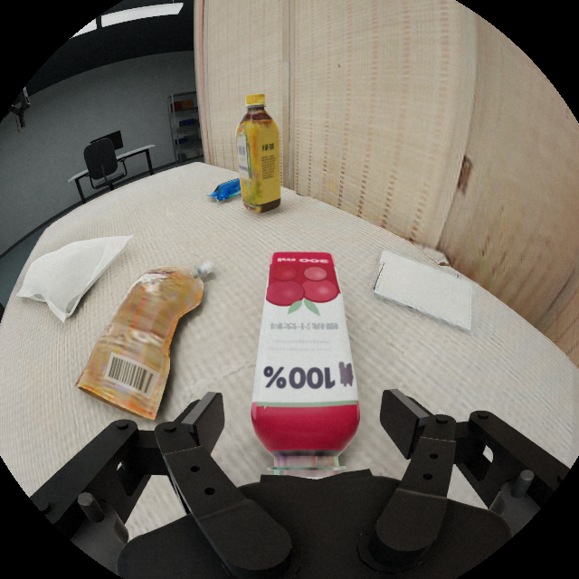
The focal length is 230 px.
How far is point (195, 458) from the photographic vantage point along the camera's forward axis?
4.6 cm

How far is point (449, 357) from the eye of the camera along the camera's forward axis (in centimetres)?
17.6

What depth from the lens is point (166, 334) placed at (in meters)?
0.187

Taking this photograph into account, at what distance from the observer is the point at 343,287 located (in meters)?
0.249

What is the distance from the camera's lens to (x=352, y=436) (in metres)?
0.098

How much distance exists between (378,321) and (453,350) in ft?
0.282

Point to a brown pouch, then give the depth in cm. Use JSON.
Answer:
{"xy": [137, 382], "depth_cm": 14.2}

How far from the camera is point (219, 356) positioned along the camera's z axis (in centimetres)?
18.6

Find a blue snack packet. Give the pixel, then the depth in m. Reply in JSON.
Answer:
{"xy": [225, 189], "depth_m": 0.432}

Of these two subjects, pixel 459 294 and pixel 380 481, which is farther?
pixel 459 294

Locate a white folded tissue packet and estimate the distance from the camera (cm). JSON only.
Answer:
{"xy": [427, 289], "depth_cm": 23.5}

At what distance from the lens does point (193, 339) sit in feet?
0.650

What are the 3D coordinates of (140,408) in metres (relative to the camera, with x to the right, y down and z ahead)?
(-0.112, 0.089, 0.131)

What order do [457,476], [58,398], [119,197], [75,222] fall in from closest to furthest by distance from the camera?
1. [457,476]
2. [58,398]
3. [75,222]
4. [119,197]

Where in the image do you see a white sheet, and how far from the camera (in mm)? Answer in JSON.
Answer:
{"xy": [58, 281], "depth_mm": 208}

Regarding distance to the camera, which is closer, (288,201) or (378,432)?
(378,432)

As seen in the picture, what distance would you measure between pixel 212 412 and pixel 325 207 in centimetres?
39.4

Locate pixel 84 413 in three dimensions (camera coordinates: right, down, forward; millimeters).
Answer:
(-188, 114, 128)

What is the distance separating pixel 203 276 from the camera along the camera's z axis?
26.5 centimetres

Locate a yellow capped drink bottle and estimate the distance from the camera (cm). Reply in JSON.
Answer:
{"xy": [262, 163], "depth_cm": 32.1}

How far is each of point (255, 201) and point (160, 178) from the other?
1.914 feet

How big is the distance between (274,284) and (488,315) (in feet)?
0.867
